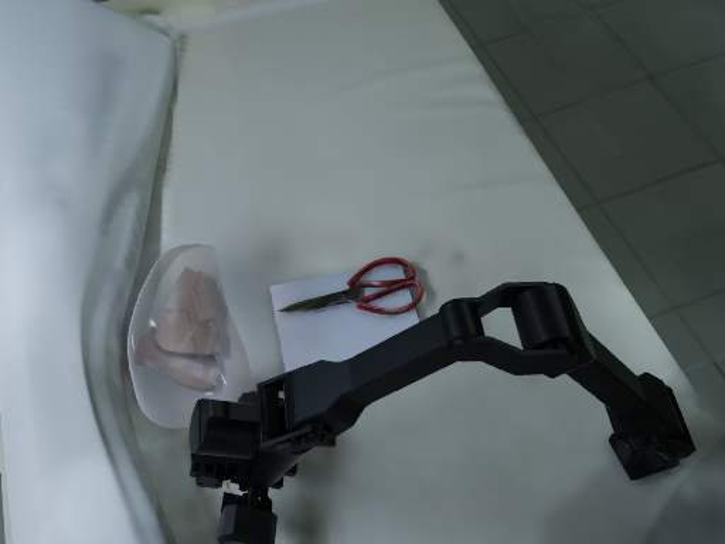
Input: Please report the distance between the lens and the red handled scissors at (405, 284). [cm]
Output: 120.3
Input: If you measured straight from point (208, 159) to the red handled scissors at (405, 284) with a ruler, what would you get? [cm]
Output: 43.3
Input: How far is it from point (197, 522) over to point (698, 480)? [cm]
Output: 62.6
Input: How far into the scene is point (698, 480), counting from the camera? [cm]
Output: 103.5
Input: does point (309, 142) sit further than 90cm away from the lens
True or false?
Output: true
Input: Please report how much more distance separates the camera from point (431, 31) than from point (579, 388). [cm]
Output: 48.4
